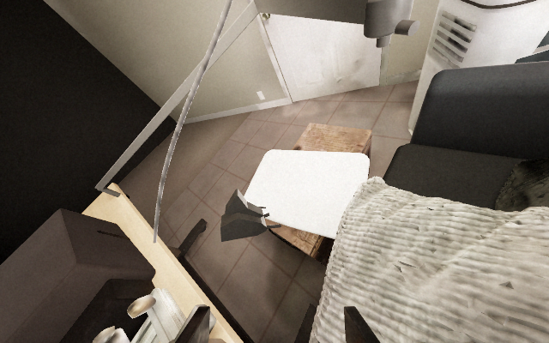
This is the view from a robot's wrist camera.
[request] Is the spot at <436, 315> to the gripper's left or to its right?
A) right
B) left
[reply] A)
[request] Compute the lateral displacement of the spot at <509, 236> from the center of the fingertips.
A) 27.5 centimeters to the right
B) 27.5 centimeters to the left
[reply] A)
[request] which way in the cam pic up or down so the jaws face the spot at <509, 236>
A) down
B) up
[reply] B)
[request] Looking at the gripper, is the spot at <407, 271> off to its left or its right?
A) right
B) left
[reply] A)
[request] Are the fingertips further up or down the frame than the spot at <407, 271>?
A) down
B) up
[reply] A)
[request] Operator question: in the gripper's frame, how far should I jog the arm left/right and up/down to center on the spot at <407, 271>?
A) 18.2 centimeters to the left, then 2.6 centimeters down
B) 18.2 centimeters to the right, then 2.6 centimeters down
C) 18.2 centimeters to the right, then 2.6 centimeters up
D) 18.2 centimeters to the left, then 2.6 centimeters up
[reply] B)
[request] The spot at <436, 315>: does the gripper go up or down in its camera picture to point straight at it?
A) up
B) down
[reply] B)
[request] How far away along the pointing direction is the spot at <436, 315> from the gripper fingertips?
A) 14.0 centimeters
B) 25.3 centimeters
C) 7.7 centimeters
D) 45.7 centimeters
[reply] C)
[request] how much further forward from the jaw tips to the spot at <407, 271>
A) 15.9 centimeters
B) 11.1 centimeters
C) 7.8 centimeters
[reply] B)
